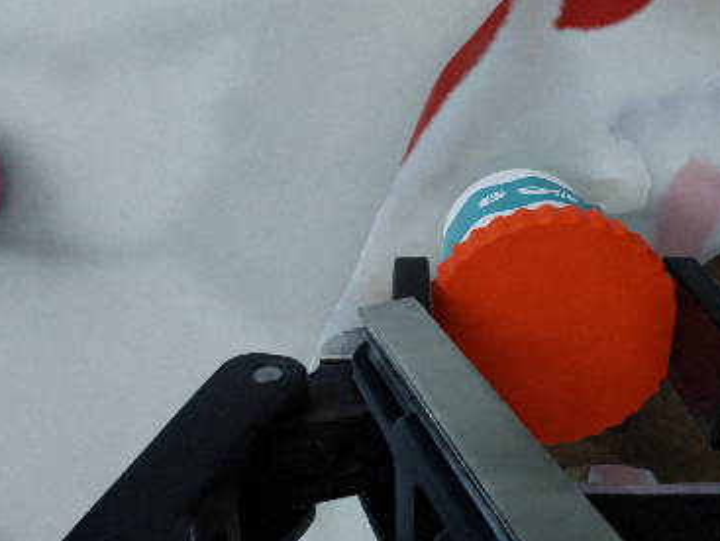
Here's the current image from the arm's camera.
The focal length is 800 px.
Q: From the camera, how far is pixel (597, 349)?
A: 15.9 cm
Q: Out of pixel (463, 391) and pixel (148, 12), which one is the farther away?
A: pixel (148, 12)
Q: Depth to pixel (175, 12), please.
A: 25.9 cm
